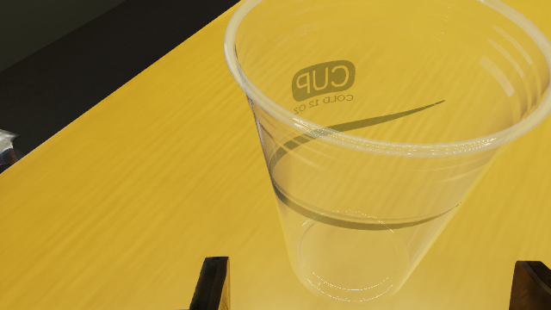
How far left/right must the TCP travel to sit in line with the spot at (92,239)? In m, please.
0.110 metres to the left

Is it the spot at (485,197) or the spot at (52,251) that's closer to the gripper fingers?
the spot at (485,197)

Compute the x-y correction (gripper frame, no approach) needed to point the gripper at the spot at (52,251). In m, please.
0.126 metres to the left, then 0.019 metres down

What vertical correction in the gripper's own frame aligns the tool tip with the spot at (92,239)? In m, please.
0.016 metres down

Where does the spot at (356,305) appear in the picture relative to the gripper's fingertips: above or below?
below

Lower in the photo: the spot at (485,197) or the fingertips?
the fingertips

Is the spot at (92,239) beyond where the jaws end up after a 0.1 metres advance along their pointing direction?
no

